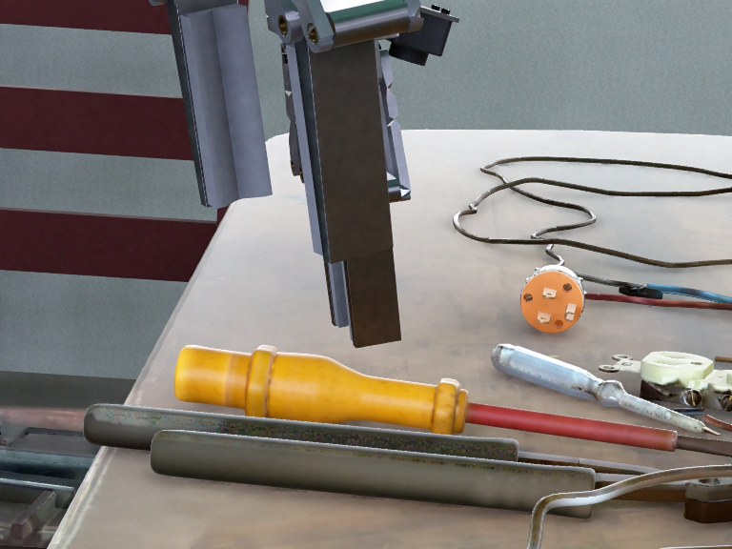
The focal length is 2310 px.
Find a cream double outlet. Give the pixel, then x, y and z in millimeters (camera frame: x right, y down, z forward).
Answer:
[660,371], at (131, 43, 1022)

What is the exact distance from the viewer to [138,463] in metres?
0.881

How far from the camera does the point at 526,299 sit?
3.767 ft

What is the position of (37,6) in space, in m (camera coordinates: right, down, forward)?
(-0.391, -0.320, 2.750)

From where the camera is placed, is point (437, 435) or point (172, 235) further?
point (172, 235)

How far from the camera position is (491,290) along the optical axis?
1.248 meters

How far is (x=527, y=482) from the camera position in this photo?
2.762 ft

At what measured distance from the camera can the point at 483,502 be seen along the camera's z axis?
846 mm

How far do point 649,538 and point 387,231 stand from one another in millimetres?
225

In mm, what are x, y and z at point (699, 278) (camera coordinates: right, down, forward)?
(190, 2, 1319)

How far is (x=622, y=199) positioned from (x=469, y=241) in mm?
227

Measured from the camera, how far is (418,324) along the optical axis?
45.38 inches

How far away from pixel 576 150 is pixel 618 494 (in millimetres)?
1068

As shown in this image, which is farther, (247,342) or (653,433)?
(247,342)

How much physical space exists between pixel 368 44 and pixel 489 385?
1.376ft

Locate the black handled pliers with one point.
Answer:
[505,476]

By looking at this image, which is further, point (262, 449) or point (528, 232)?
point (528, 232)

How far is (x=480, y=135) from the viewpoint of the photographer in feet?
6.067

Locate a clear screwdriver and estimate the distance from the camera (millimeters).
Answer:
(613, 396), 1009 millimeters

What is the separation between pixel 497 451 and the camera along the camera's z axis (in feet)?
2.872
